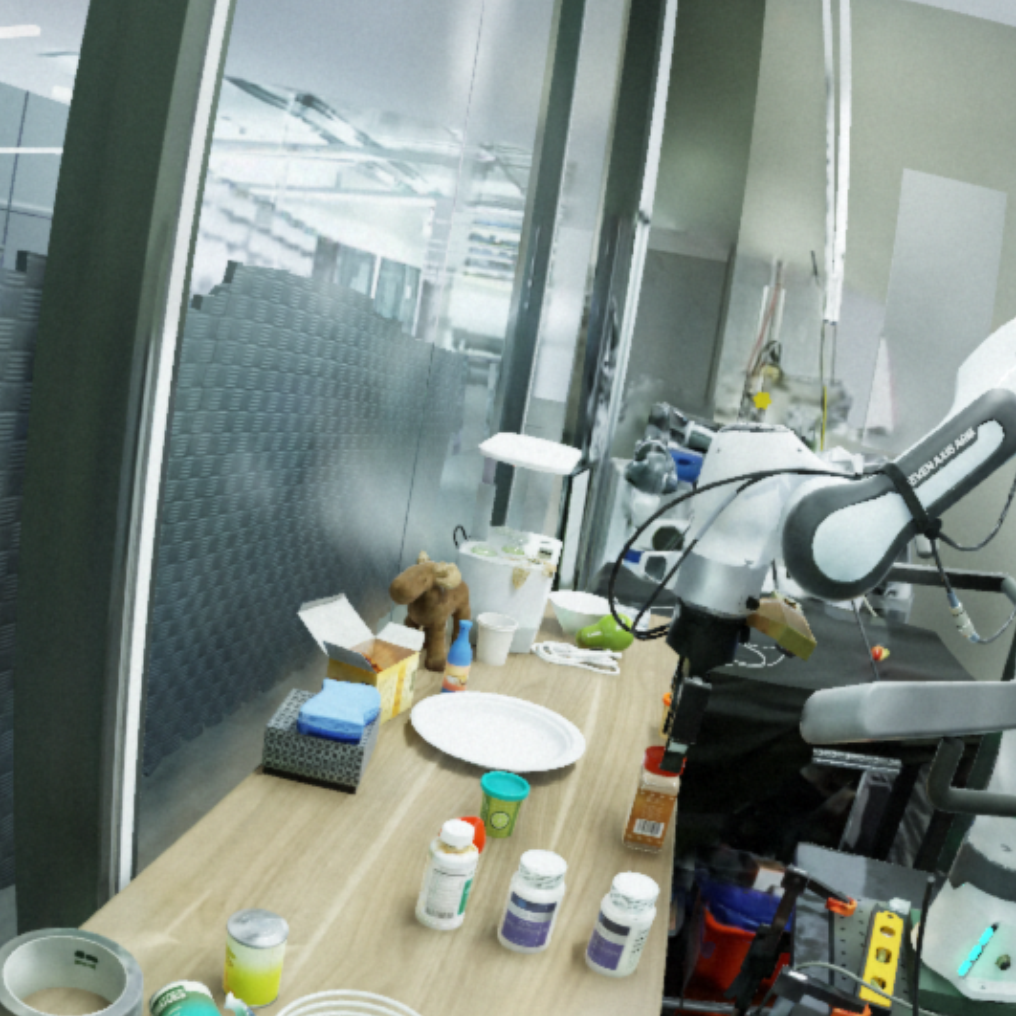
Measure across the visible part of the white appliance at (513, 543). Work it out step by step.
Real size ≈ 18.5 cm
Opposite edges: (453, 530), (560, 554)
Apparent size = √((560 - 453)² + (554 - 530)²) = 110 px
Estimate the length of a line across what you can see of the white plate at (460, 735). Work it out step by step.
Real size ≈ 21.6 cm
Opposite edges: (411, 715), (585, 750)
Apparent size = √((585 - 411)² + (750 - 715)²) = 177 px
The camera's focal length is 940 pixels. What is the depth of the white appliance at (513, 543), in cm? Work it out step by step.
Distance from the camera = focal length · real size / apparent size = 940 · 18.5 / 110 = 158.1 cm
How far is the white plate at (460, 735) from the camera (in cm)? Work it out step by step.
Distance from the camera = focal length · real size / apparent size = 940 · 21.6 / 177 = 114.7 cm
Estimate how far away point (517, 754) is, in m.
1.09
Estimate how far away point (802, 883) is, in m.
0.98
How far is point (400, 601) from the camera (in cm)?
124.8
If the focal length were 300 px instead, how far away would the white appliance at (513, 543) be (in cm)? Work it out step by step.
Distance from the camera = focal length · real size / apparent size = 300 · 18.5 / 110 = 50.5 cm
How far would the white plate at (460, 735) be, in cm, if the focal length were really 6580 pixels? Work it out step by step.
Distance from the camera = focal length · real size / apparent size = 6580 · 21.6 / 177 = 803.0 cm
